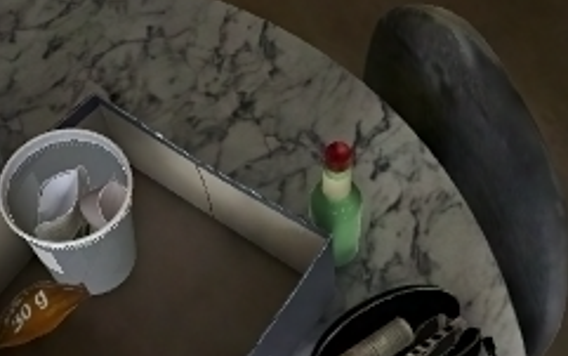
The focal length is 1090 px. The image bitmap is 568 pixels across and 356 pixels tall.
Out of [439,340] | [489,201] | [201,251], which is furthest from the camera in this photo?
[489,201]

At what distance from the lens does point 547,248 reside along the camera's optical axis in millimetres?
1024

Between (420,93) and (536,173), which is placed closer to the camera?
(536,173)

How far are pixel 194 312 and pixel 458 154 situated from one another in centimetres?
34.8

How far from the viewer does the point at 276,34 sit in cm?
119.5

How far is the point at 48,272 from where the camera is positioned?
1.053m

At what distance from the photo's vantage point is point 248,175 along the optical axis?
3.630 ft

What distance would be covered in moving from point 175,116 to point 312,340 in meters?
0.288

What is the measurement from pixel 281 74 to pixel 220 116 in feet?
0.272

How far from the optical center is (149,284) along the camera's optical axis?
1044 millimetres

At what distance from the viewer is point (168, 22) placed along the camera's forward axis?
1.207 meters

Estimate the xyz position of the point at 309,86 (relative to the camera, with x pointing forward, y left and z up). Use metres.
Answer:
(1.160, -0.027, 0.097)

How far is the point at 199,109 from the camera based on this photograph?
1.148 meters

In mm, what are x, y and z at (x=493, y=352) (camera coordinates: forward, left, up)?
(971, -188, -156)

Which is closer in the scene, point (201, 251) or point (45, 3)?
point (201, 251)

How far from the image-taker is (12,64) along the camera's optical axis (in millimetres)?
1183
